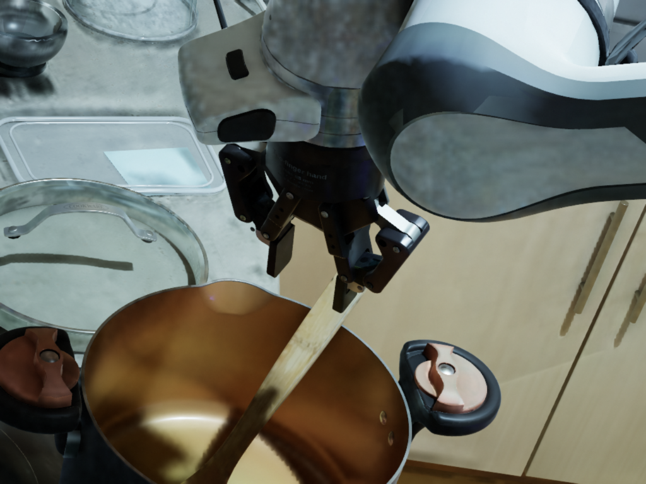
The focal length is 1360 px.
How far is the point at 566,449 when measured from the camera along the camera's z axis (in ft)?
7.25

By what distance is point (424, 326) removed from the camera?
2.04 metres

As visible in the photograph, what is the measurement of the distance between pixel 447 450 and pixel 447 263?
1.246 ft

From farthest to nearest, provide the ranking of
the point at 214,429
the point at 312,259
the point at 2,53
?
the point at 312,259, the point at 2,53, the point at 214,429

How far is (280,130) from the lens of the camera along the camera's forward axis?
73.5cm

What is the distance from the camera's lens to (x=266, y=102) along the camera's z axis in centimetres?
71.9

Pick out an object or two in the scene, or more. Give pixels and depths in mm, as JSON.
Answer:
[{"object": "wooden spoon", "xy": [301, 344], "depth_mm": 973}]

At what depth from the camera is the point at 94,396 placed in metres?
0.96

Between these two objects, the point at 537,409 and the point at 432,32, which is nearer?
the point at 432,32

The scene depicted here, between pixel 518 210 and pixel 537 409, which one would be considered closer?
pixel 518 210

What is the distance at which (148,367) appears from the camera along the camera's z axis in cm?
100.6

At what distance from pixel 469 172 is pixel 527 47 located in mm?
60

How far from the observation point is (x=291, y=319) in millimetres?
1002

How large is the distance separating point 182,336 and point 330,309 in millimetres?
112

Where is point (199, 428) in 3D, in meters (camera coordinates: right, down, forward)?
(-0.095, 0.144, 1.044)

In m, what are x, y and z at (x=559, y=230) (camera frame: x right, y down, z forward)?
(0.338, -0.017, 1.945)

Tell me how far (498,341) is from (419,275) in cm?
18.1

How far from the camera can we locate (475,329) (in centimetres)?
205.0
